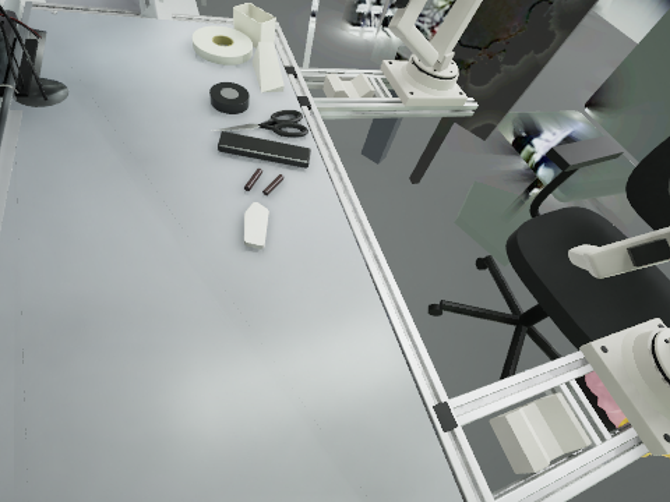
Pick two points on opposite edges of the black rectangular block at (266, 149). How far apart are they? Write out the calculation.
Physical span ≈ 14.1 cm
Opposite edges: (219, 140), (309, 158)
Span in pixels = √((309 - 219)² + (158 - 140)²) = 92 px
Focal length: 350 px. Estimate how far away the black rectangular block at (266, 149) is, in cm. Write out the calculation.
Depth = focal length · physical span / span in pixels = 350 · 14.1 / 92 = 53.6 cm
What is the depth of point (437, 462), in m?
0.371
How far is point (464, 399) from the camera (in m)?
0.417
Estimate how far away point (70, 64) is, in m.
0.586
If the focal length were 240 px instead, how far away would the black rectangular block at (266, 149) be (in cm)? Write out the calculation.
Depth = focal length · physical span / span in pixels = 240 · 14.1 / 92 = 36.8 cm
